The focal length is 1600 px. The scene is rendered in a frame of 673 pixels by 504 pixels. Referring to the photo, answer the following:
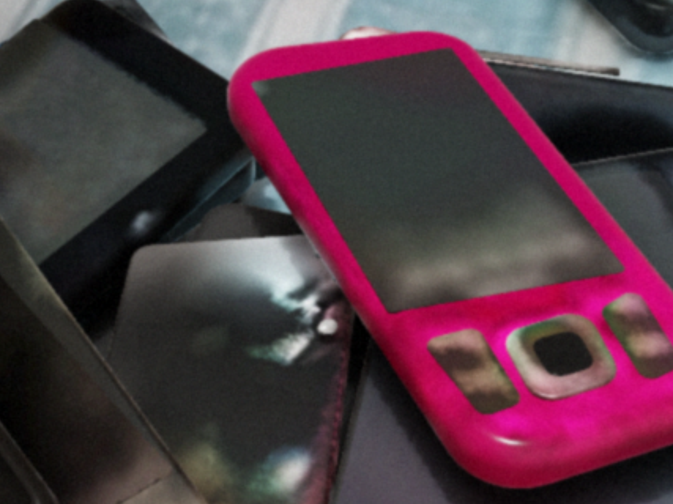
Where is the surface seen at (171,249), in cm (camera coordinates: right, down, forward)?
(-3.2, 0.0, 31.3)

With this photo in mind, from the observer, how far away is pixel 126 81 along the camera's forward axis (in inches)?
13.73

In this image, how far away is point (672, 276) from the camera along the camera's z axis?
0.289 meters

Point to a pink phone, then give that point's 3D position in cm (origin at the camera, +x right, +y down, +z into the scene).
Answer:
[481,196], at (2.6, -1.0, 28.8)

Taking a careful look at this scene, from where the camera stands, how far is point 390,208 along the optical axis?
0.285 metres

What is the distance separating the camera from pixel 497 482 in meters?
0.251

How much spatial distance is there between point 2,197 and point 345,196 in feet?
0.261

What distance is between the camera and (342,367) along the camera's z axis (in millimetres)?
294

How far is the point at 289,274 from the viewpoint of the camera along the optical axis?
0.308 m

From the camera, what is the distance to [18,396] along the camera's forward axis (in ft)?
0.903

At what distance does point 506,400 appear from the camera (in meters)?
0.253

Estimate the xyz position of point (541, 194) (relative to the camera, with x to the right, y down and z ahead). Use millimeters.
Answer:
(37, -10, 288)
